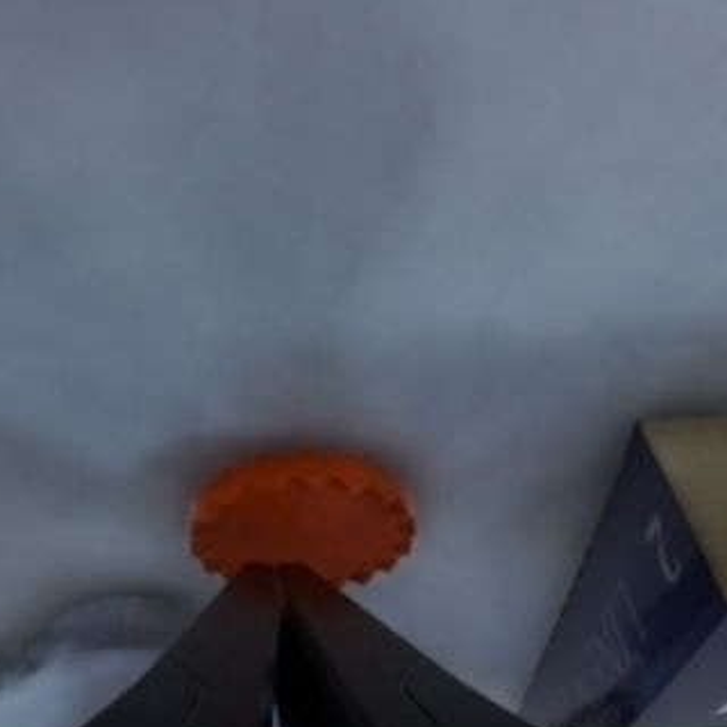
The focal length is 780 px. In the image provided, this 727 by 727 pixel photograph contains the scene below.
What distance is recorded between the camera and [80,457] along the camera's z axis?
9.8cm

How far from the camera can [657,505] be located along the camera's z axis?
0.098m

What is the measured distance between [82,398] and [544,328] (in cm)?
5.5

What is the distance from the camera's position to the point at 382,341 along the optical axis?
0.290ft

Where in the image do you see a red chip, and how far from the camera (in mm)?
[330,507], 103 mm

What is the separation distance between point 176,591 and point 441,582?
0.153ft

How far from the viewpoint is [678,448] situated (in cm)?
9.9

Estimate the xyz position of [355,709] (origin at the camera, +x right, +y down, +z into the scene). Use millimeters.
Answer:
(0, 29, 62)

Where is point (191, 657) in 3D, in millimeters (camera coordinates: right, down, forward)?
(-16, 28, 69)

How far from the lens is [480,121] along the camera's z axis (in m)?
0.069

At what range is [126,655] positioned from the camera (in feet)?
0.376

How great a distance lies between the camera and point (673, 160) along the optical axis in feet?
0.238

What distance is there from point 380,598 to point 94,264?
85 mm

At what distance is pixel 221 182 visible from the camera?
71 millimetres
